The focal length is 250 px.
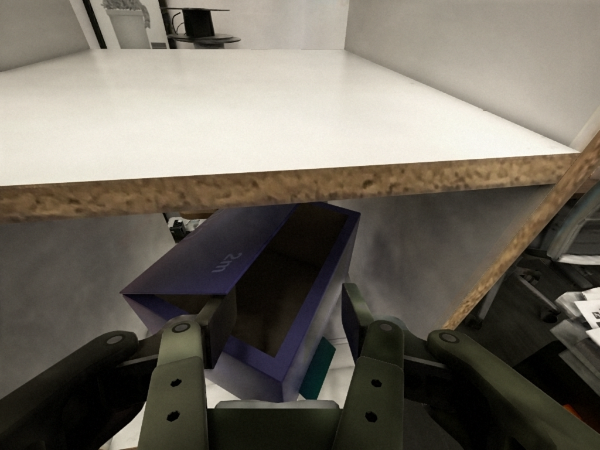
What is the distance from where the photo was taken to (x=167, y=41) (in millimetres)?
909

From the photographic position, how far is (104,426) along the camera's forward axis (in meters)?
0.075

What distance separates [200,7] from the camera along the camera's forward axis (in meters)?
0.879

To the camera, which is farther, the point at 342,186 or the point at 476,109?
the point at 476,109

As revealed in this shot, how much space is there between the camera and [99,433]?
73 mm

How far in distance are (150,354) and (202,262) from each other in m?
0.068

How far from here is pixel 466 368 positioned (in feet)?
0.227

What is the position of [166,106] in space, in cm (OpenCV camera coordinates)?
(-6.4, -5.7, 12.0)

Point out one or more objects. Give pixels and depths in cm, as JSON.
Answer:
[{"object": "filament spool", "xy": [201, 23], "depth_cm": 74.0}]

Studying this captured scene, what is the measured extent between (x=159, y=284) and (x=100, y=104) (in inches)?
3.93

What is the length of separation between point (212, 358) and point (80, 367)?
0.041 meters

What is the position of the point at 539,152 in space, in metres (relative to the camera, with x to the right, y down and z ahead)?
(0.083, -0.025, 0.087)

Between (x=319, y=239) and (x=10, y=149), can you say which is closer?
(x=10, y=149)

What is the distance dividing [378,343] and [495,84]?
12.7 centimetres

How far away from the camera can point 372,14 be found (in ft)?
0.743

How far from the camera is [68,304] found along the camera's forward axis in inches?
8.48

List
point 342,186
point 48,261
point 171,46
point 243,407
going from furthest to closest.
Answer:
point 171,46 > point 48,261 > point 342,186 > point 243,407

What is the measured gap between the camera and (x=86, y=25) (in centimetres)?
88.0
